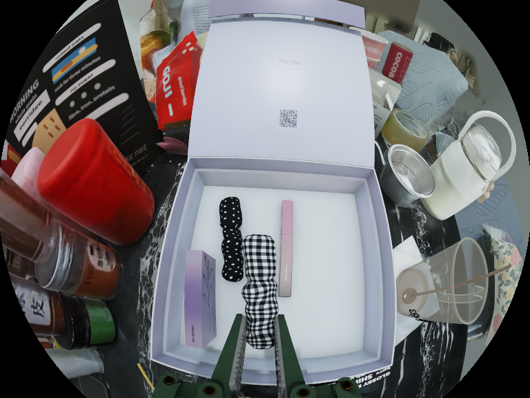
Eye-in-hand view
Operator: To point the jaws dead-on at the red canister at <114, 208>, how much should they move horizontally and vertically in the tool frame?
Robot: 159 mm to the left; 91 mm up
Operator: how far ahead along the gripper direction is the spice jar at <97, 279>
Robot: ~14 mm
Operator: Is the small silver cup at <399, 184> left or right of the gripper, and by how much?
Robot: 184 mm to the right
Operator: please estimate depth for the small silver cup at <399, 184>
Robot: ~201 mm
Operator: how much sideways and how much vertical for the gripper to target the cream thermos bottle at <453, 183>
Robot: 277 mm to the right; 124 mm up
